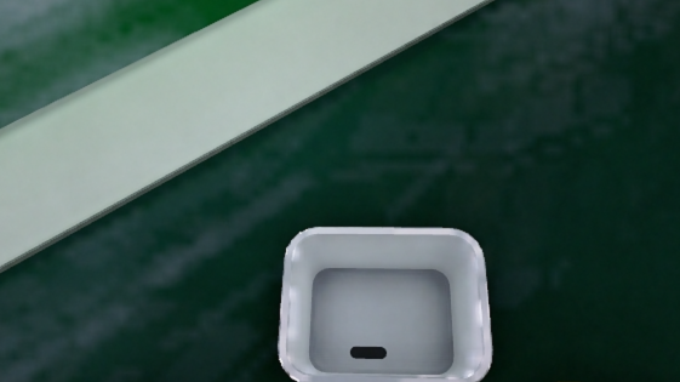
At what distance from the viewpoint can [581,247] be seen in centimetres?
12.2

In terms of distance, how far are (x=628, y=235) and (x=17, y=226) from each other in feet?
0.539

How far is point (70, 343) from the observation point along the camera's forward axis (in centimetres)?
12.0

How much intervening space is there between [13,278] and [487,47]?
0.496 ft

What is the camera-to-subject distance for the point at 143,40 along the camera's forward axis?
164 millimetres

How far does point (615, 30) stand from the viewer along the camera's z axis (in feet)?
0.479

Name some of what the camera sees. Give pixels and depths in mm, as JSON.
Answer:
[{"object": "white adapter shell", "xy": [341, 280], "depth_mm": 119}]

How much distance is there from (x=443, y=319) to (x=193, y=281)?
2.56 inches

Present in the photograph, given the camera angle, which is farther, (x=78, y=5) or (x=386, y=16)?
(x=78, y=5)

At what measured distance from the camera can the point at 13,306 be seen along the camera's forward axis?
0.124 m

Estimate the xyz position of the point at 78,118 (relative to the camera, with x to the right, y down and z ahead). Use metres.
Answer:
(-0.078, -0.022, 0.141)

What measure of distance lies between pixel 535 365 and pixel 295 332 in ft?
0.199

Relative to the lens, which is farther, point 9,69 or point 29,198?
point 9,69

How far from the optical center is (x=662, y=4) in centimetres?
14.9

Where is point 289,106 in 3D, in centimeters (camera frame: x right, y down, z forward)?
(-1.5, -2.5, 13.9)

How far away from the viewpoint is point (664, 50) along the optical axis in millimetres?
143

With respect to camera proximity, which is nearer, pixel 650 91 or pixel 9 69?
pixel 650 91

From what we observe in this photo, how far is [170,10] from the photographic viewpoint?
0.168m
